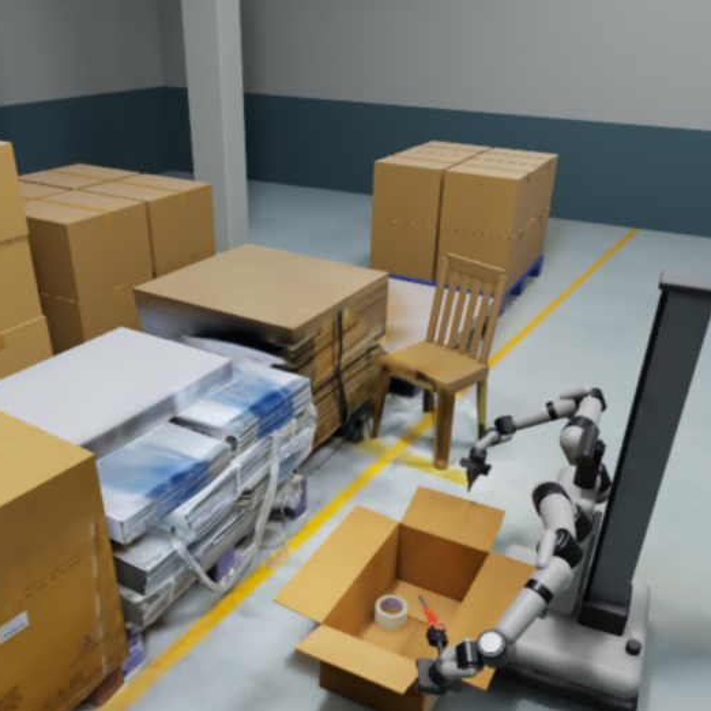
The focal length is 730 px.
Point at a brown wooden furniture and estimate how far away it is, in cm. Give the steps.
Pixel: (444, 379)
Endpoints: (389, 354), (488, 368)
Span in the image = sqrt((488 - 389)^2 + (368 - 354)^2) = 100 px
Physical span ≈ 44.0 cm
Distance from the camera = focal length * physical span / span in the image = 730 * 44.0 / 100 = 321.2 cm
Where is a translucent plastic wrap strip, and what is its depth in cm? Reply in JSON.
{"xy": [241, 564], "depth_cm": 245.6}
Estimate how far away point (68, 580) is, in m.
1.718
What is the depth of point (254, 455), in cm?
237.7
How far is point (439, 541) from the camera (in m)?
2.404
